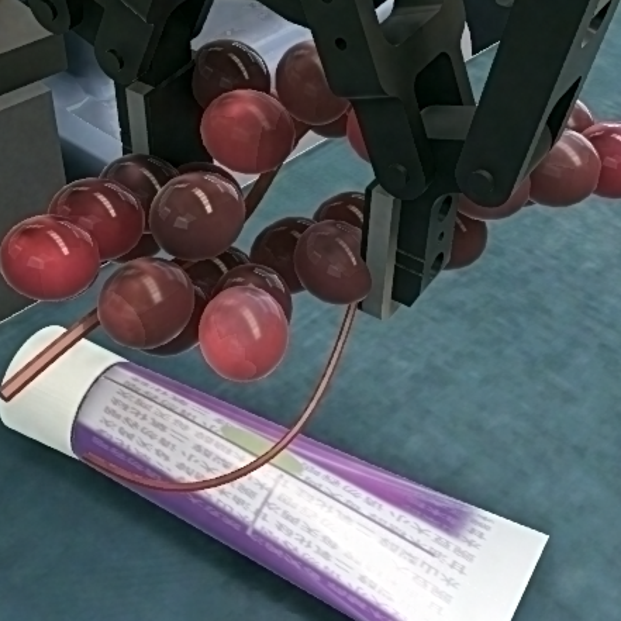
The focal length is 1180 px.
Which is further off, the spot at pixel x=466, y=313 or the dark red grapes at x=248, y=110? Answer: spot at pixel x=466, y=313
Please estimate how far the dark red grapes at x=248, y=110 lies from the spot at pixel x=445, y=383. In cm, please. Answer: 16
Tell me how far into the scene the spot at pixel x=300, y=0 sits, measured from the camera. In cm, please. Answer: 22
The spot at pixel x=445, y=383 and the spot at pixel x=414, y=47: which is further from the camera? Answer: spot at pixel x=445, y=383
